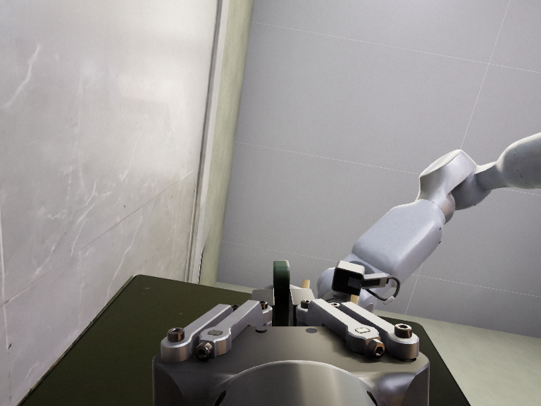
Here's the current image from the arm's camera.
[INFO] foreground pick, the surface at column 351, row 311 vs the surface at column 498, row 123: surface at column 351, row 311
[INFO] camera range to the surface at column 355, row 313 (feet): 0.4
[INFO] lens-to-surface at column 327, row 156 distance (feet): 6.0
